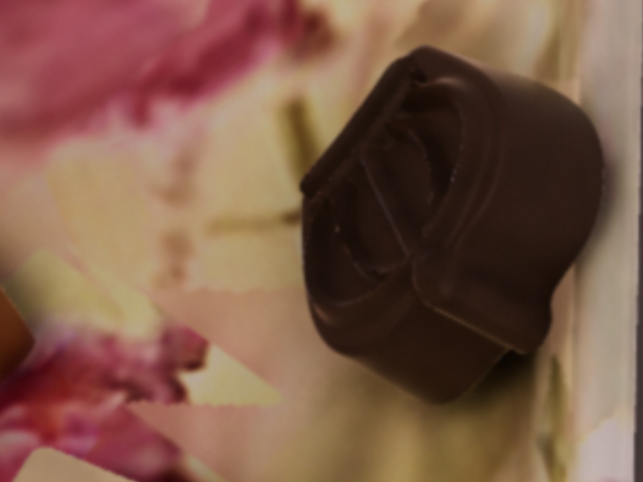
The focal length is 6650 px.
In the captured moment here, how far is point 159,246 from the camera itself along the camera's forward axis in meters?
0.578

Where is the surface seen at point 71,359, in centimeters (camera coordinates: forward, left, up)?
(57.5, 2.2, -1.0)

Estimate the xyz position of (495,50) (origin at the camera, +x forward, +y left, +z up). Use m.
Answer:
(0.578, -0.015, 0.017)

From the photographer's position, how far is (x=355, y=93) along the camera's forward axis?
580 mm

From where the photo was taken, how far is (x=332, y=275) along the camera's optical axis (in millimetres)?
557

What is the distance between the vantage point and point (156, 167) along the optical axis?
58.3cm

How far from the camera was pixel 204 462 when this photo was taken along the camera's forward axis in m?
0.566

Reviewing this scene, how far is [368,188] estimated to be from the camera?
1.827 feet

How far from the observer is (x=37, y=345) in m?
0.577

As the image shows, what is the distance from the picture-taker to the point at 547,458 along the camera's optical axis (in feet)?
1.801

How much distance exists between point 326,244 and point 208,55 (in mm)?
35

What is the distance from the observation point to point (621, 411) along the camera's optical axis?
0.539 m

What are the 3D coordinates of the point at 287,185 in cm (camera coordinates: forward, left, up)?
(57.7, 0.3, 0.5)
